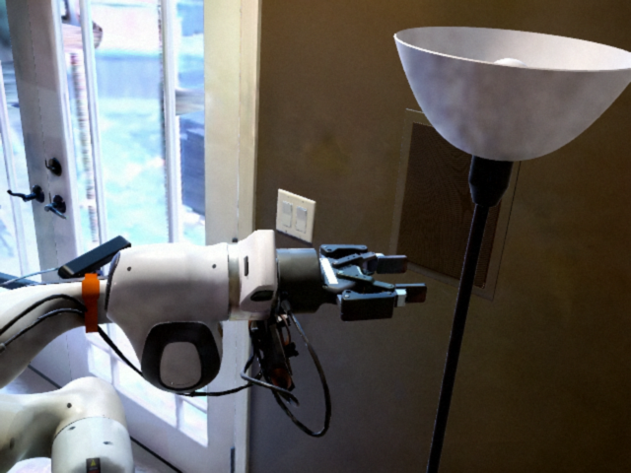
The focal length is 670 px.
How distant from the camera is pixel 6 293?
0.763m

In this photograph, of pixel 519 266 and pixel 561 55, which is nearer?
pixel 561 55

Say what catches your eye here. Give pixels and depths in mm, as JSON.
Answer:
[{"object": "floor lamp", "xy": [502, 93], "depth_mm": 607}]

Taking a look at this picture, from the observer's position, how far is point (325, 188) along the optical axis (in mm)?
1588

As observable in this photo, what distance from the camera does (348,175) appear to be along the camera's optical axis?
153.5 cm

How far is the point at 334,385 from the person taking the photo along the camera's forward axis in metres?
1.781

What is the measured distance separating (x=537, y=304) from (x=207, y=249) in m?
0.853

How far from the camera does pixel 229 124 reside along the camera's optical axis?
1715mm

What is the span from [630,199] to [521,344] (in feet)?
1.280

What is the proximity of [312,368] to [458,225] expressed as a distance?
2.110 ft

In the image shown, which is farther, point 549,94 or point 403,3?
point 403,3

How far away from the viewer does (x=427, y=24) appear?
4.274 ft

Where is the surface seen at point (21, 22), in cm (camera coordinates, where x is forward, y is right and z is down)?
(213.3, -94.3, -68.7)

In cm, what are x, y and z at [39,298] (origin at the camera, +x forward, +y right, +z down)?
(77.2, -32.0, 7.2)

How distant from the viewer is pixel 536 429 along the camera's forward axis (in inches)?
56.73

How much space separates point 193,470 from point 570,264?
1612mm

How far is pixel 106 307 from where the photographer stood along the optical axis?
0.702 metres

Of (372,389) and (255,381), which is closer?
(255,381)
